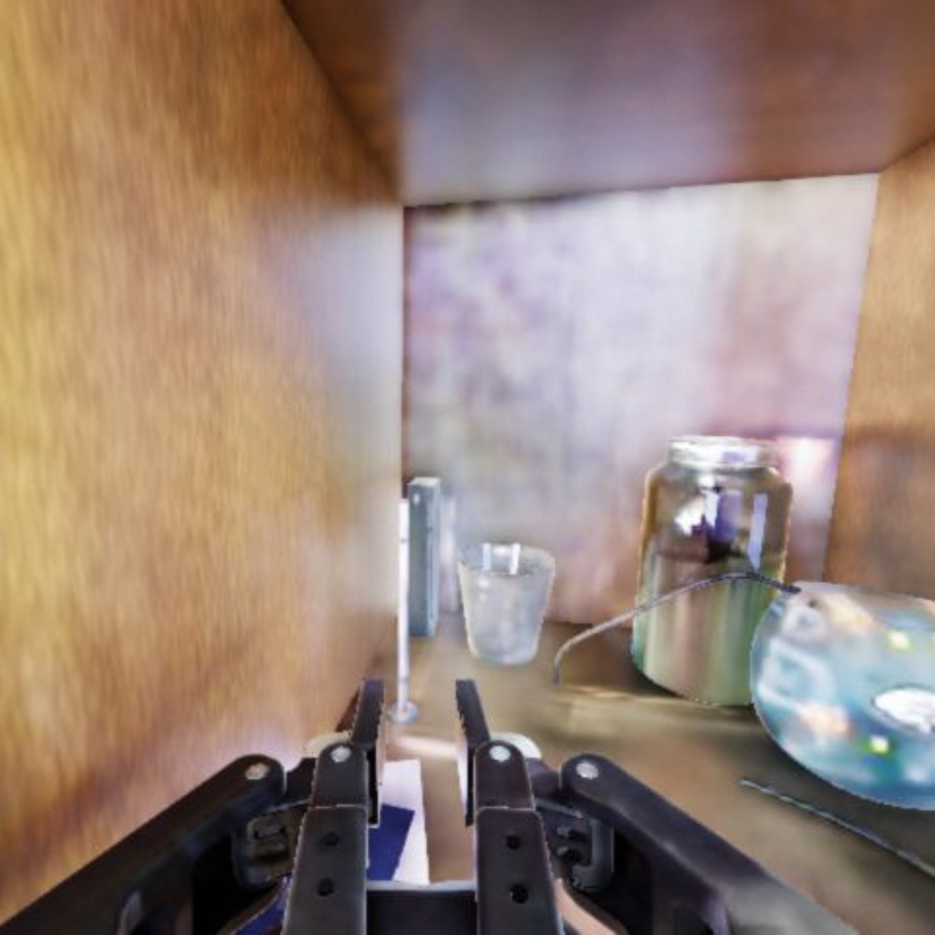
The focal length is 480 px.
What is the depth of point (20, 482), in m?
0.096
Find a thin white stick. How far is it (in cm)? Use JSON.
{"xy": [402, 713], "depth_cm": 29.3}
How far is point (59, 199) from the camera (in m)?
0.102
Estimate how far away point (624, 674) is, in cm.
33.9
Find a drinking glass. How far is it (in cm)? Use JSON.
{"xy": [515, 587], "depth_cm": 32.5}
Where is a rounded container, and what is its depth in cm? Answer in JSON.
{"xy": [877, 721], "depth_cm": 21.6}
